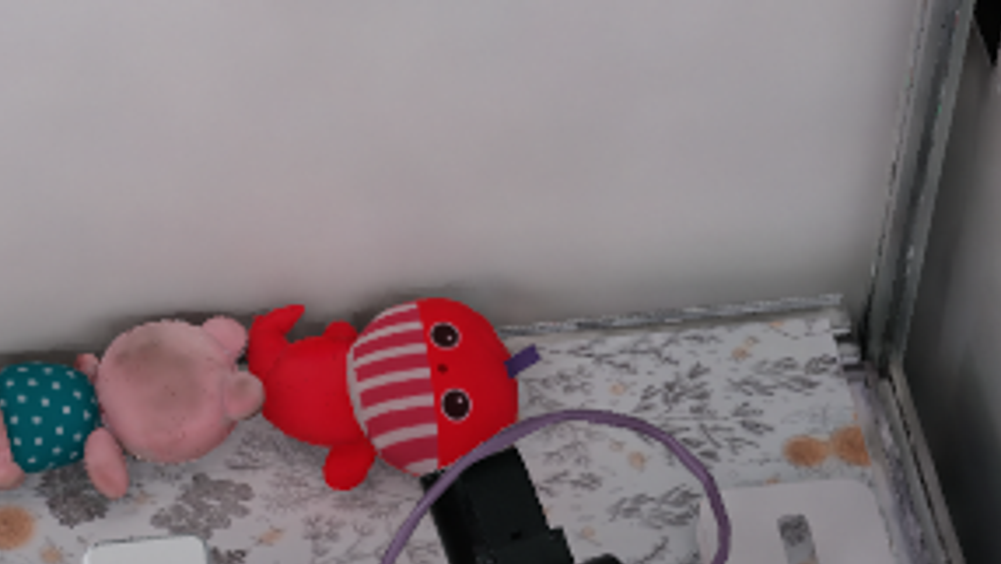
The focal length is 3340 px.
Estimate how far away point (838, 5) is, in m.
2.289
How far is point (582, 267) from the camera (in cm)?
245.8
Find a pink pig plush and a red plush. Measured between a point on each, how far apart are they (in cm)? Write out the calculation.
Pink pig plush: at (194, 387), depth ≈ 233.2 cm
Red plush: at (418, 422), depth ≈ 231.8 cm
Difference in the image plane ≈ 15.8 cm
Depth difference = 233.2 - 231.8 = 1.4 cm
Straight-line distance = √(difference in the image plane² + depth difference²) = √(15.8² + 1.4²) = 15.9 cm
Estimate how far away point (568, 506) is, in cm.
236.6
